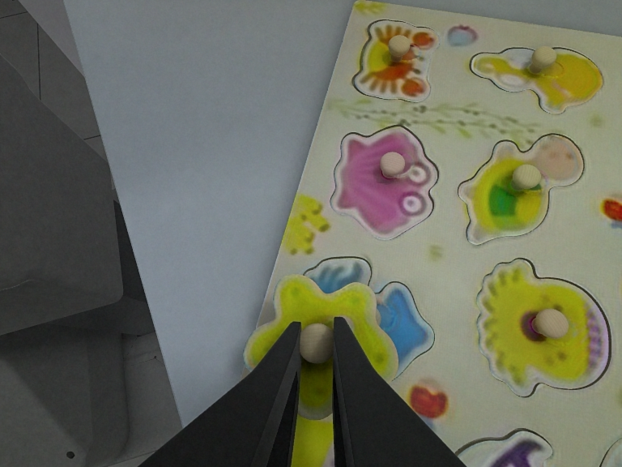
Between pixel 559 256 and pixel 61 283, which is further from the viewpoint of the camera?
pixel 61 283

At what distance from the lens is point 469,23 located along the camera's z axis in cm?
21.4

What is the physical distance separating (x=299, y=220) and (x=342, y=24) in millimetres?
137

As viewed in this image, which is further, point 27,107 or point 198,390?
point 27,107

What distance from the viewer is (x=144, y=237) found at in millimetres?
183

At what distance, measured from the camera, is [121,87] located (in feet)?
0.705

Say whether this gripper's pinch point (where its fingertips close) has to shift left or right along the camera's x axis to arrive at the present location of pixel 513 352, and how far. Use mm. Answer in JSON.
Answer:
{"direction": "right", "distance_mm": 84}

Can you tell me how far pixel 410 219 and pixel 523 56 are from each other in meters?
0.123

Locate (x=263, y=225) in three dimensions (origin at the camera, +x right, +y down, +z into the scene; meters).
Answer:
(-0.024, -0.004, 0.183)

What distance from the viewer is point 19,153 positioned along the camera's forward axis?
0.851 ft

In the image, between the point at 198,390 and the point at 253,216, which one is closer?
the point at 198,390

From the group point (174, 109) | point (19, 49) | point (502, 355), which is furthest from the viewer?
point (19, 49)

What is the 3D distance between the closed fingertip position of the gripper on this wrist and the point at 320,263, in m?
0.058

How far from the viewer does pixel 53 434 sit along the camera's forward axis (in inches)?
18.40

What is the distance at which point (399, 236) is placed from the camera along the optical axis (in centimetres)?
17.1

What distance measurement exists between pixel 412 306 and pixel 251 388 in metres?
0.104

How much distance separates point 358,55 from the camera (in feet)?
0.685

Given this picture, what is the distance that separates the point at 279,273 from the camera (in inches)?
6.53

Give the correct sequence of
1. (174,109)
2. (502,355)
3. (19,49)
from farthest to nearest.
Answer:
(19,49) > (174,109) > (502,355)

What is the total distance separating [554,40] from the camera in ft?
0.681

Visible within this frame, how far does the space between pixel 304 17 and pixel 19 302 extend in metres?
0.300

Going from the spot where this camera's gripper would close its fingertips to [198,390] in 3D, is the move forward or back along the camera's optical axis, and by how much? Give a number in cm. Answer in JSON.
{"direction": "forward", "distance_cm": 4.3}

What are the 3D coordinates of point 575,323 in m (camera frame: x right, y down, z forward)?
(0.114, 0.039, 0.156)

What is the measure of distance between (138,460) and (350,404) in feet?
3.153

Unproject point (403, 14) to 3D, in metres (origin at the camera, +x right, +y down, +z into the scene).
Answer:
(0.056, -0.132, 0.218)

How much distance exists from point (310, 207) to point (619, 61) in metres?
0.194

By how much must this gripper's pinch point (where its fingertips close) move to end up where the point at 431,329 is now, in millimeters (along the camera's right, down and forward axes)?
(50, 9, 41)
